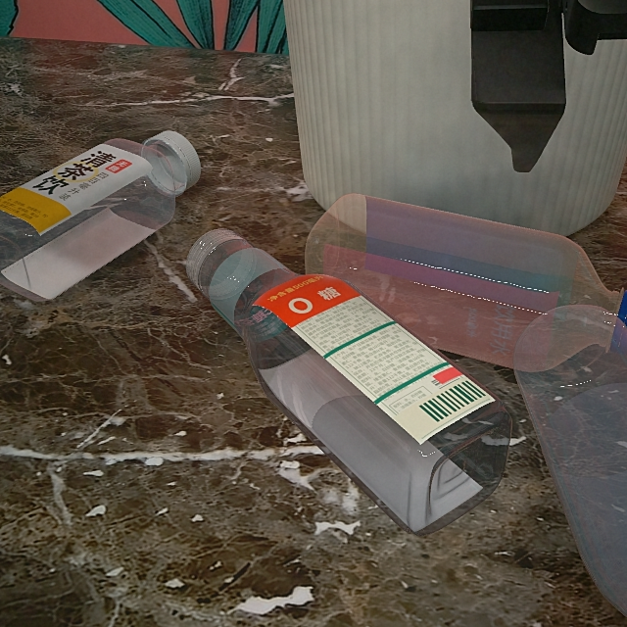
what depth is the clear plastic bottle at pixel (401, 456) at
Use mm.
337 millimetres
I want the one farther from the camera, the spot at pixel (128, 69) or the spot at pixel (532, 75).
The spot at pixel (128, 69)
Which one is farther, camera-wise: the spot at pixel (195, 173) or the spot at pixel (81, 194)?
The spot at pixel (195, 173)
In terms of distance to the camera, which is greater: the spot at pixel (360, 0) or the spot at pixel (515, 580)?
The spot at pixel (360, 0)
